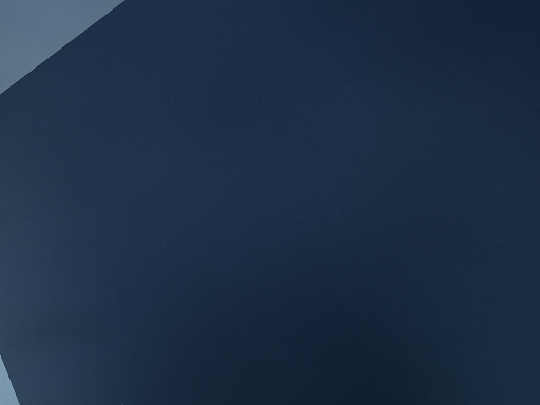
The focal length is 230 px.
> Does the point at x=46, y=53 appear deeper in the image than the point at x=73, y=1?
yes
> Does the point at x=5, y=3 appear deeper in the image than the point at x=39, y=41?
no
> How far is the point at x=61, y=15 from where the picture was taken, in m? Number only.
1.44
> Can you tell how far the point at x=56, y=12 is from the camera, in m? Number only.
1.41
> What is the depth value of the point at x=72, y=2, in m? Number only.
1.38
